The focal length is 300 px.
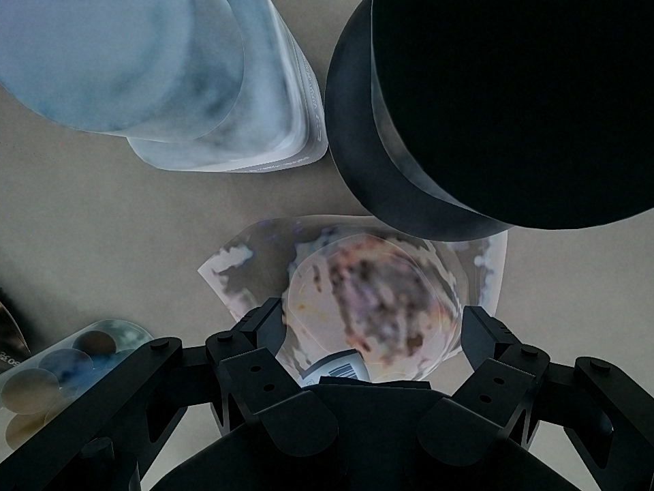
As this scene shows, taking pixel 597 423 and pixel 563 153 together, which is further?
pixel 597 423

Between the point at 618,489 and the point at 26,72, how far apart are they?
0.15 m

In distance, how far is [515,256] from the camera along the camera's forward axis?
6.16 inches

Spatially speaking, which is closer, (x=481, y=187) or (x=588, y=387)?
(x=481, y=187)

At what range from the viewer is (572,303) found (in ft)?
0.52

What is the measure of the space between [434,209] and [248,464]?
0.202 feet

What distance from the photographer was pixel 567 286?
0.511 feet

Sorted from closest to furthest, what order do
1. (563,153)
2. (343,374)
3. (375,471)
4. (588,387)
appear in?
(563,153), (375,471), (588,387), (343,374)

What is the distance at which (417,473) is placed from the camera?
5.3cm

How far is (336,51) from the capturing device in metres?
0.06

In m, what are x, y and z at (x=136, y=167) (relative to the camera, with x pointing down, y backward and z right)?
(-0.042, -0.176, -0.100)

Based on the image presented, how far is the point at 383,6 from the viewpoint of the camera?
0.03m

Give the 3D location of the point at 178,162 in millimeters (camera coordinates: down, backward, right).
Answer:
(-23, -90, -40)

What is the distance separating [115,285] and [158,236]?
0.04 m

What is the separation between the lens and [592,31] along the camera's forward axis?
22mm

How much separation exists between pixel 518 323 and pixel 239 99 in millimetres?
181

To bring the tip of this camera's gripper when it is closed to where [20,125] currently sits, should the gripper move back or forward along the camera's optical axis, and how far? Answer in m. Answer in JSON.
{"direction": "forward", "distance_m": 0.031}

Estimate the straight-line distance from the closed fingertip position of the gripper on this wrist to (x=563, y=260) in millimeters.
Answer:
112

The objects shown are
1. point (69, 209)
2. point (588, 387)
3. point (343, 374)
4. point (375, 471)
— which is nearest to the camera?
point (375, 471)

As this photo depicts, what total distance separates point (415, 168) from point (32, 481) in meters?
0.08

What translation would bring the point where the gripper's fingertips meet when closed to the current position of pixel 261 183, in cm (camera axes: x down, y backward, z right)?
(-6.9, -1.9, -5.8)

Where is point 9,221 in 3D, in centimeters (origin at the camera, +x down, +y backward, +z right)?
(-1.4, -19.5, -17.8)

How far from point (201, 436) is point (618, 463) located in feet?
0.75

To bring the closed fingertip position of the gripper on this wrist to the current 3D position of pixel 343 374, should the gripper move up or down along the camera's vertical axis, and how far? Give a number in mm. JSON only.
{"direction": "down", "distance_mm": 23}

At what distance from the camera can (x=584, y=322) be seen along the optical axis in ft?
0.52

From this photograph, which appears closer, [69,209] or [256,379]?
[256,379]

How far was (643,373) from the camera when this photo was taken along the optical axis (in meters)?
0.16
